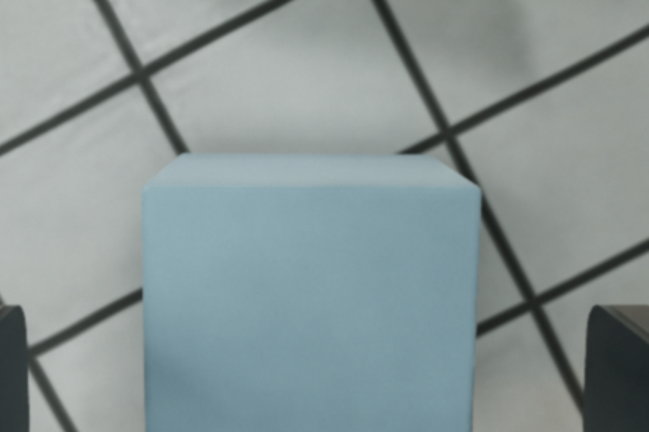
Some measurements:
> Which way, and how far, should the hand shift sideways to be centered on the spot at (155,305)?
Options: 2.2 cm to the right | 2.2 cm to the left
2.2 cm to the left
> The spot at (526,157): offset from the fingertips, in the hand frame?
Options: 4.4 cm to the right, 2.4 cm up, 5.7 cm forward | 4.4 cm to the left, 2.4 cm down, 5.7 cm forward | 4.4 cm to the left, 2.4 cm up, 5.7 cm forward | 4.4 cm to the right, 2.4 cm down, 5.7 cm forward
4.4 cm to the right, 2.4 cm up, 5.7 cm forward
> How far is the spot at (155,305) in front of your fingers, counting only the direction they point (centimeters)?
0.7 cm
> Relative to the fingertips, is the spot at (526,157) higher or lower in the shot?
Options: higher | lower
higher
